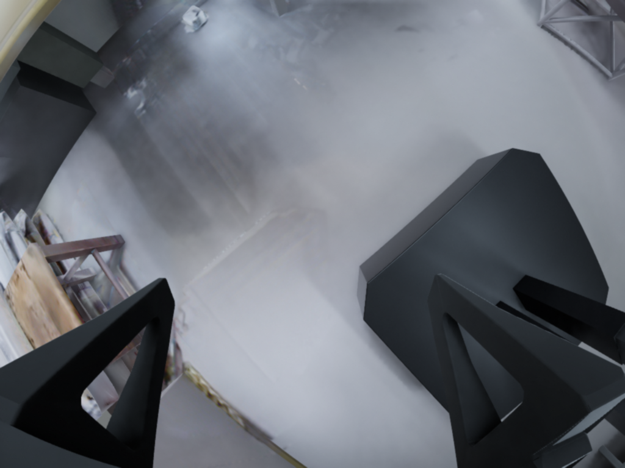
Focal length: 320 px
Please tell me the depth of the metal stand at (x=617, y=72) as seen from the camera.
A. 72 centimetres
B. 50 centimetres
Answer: A
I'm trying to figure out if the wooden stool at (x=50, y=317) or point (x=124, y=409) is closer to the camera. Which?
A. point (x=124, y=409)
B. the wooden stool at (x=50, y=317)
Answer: A
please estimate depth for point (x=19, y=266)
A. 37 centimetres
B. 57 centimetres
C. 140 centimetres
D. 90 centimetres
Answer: B
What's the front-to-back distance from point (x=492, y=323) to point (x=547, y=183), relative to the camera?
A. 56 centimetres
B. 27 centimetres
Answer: A
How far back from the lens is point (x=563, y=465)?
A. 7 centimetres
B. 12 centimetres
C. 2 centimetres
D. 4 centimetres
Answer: D
